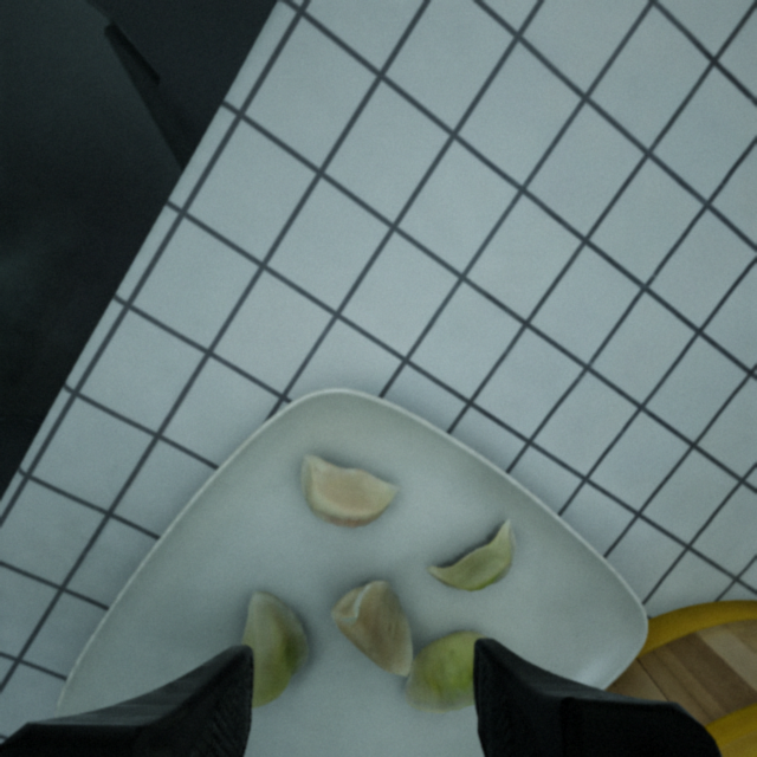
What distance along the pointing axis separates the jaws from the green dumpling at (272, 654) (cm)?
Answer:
~7.9 cm
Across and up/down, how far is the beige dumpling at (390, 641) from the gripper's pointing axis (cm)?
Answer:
right by 1.0 cm; down by 2.8 cm
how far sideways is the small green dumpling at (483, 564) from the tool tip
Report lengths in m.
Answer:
right by 0.055 m
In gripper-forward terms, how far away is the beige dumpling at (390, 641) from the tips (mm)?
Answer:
~90 mm
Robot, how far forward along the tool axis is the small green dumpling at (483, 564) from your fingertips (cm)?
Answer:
~8.8 cm
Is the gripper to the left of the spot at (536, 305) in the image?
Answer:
yep
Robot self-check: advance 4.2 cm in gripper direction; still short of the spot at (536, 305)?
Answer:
yep
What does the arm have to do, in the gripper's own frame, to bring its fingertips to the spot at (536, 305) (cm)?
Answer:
right by 8.0 cm; up by 13.4 cm; forward by 7.0 cm
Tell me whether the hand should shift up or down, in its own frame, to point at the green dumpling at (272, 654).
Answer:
down
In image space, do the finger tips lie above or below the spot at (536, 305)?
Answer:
below
